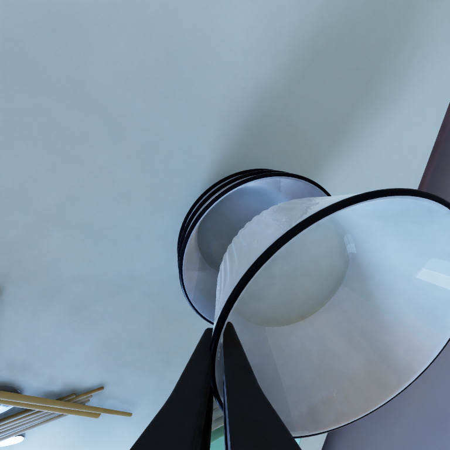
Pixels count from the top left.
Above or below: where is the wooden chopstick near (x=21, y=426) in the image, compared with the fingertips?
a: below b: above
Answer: a: below
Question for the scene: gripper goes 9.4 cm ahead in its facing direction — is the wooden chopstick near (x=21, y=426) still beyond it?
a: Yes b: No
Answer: b: No
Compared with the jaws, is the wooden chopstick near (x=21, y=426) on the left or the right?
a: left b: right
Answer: a: left
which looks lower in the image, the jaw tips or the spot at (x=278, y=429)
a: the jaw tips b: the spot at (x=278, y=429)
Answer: b: the spot at (x=278, y=429)
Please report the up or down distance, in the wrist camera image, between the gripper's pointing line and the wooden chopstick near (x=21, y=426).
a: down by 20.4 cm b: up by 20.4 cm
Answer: a: down by 20.4 cm
